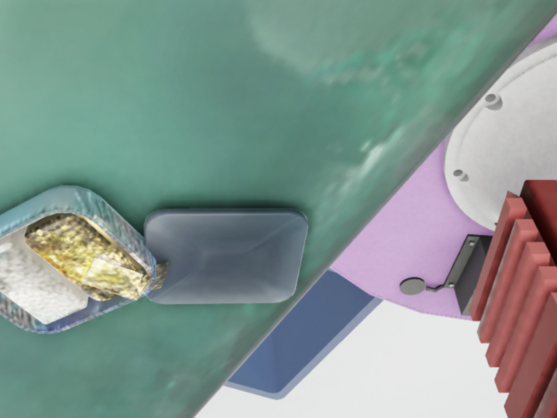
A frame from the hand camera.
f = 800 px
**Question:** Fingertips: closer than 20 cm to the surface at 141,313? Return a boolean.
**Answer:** True

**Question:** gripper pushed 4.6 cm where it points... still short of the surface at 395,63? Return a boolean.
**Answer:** True

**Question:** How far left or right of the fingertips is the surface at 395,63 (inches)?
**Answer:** Best guess: 2.0 in to the right.

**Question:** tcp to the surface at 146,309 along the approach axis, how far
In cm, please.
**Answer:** Close to 7.8 cm.

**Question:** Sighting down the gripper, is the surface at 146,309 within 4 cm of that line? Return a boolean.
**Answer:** False

